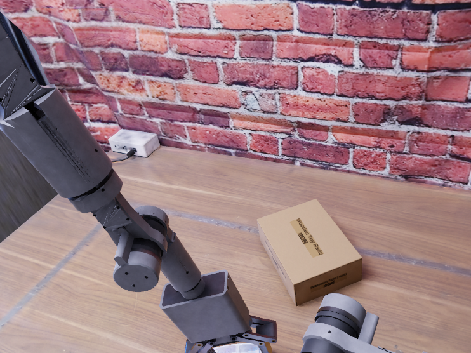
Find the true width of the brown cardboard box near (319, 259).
156 mm
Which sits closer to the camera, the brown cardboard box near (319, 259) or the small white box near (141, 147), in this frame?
the brown cardboard box
